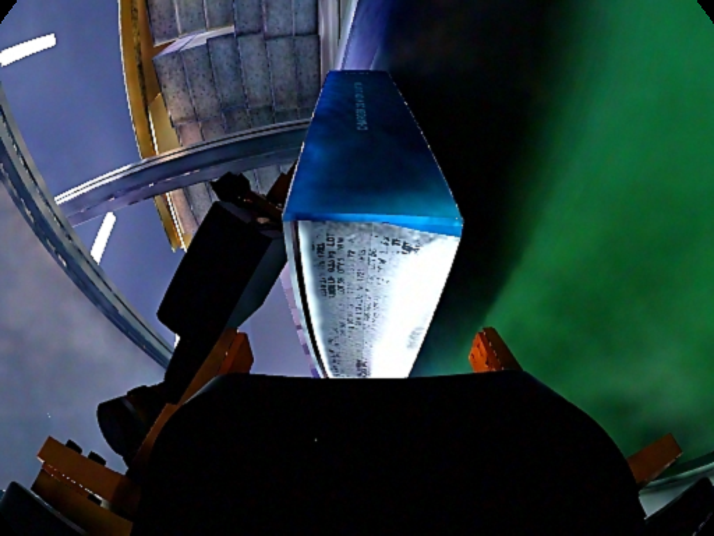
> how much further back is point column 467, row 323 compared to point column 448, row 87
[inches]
1.6
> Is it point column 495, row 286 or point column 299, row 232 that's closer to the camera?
point column 299, row 232
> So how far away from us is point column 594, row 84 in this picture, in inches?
2.2
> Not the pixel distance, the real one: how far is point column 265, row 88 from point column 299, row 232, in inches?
14.9
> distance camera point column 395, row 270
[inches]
3.0
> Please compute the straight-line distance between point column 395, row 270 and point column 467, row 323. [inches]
4.3
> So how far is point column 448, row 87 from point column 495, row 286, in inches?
4.0
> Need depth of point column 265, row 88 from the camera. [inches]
13.6
